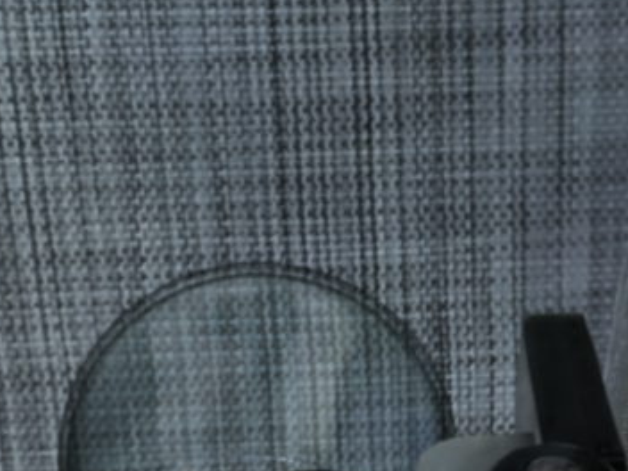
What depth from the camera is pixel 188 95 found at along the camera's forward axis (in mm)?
360

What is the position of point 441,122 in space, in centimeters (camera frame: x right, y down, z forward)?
(3.1, -2.7, 36.1)

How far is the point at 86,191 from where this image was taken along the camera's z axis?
0.367 metres

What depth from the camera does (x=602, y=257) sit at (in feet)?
1.217

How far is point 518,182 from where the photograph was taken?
366 mm

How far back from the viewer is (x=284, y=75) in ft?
1.177

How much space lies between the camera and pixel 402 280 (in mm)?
373

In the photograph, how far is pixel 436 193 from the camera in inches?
14.43

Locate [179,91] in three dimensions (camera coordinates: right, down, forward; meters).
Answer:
(-0.032, -0.034, 0.360)

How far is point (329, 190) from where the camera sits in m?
0.366

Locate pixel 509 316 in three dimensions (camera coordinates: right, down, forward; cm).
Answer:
(4.9, 2.0, 37.6)

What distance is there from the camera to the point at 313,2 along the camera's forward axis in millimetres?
353
